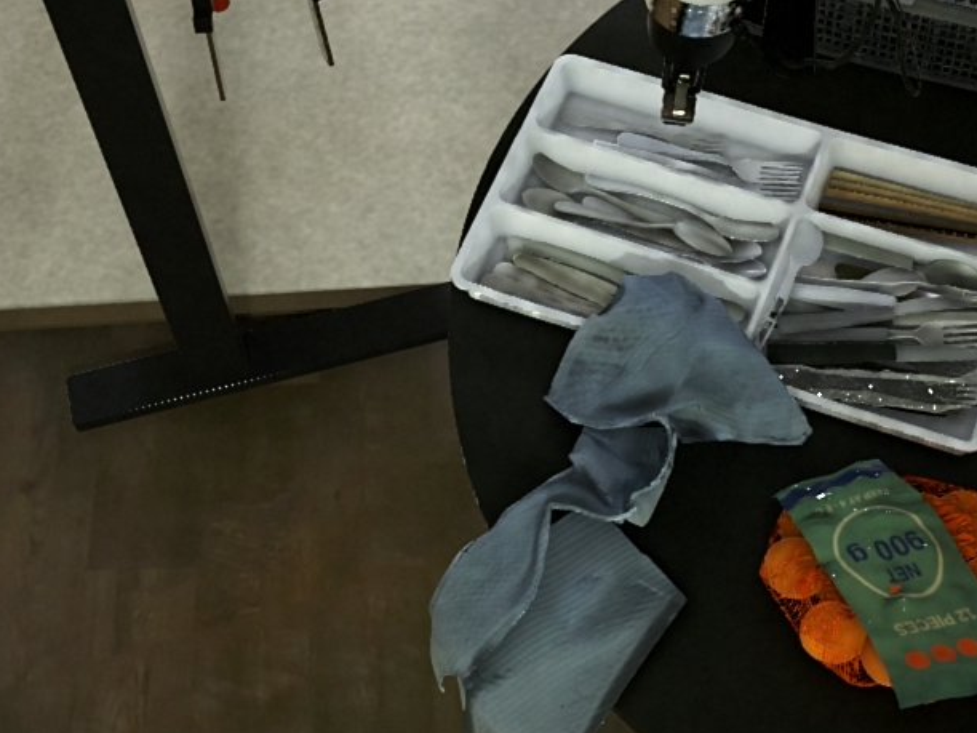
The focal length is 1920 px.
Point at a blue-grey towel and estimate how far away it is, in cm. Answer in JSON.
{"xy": [531, 668], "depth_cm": 162.0}
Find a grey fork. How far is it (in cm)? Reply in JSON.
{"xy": [843, 335], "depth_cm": 173.0}
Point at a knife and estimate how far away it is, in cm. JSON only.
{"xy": [840, 356], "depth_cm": 171.3}
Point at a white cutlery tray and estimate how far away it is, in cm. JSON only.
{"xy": [717, 117], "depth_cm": 188.5}
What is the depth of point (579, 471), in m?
1.671
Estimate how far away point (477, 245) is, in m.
1.816
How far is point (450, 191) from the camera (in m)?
2.776
